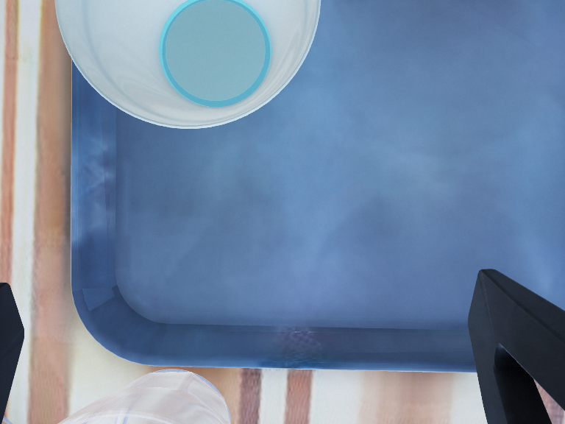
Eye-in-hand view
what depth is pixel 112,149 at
24.3 cm
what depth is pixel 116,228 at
24.6 cm
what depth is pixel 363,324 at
24.9 cm
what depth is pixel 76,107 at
23.1 cm
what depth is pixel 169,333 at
24.5 cm
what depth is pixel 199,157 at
24.5 cm
